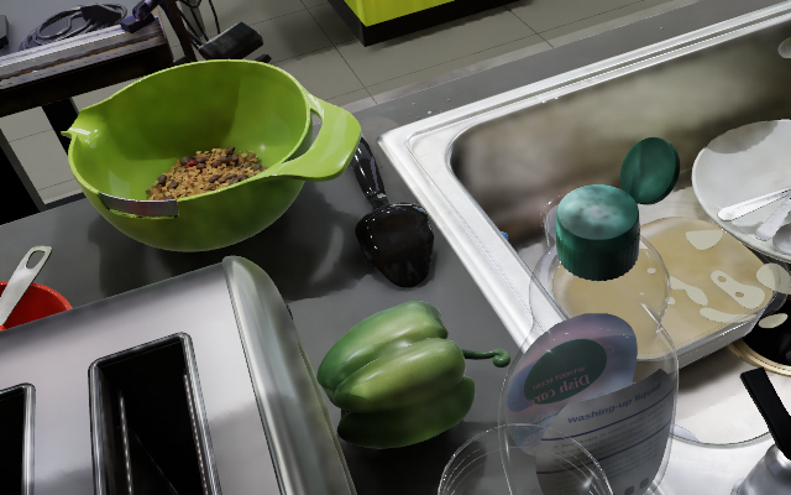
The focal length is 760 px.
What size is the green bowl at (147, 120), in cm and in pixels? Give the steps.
Physical span ≈ 18.5 cm
Edges: (96, 210), (313, 95)
Span in pixels = sqrt((313 - 96)^2 + (210 - 95)^2) = 246 px
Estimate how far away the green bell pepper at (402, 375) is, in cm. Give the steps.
Physical span ≈ 8.8 cm
Edges: (347, 442), (444, 326)
Span in pixels = sqrt((444 - 347)^2 + (442 - 326)^2) = 151 px
Depth = focal length * physical span / span in pixels = 760 * 8.8 / 151 = 44.3 cm
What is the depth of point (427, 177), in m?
0.65
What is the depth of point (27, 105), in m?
0.87
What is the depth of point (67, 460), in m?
0.24
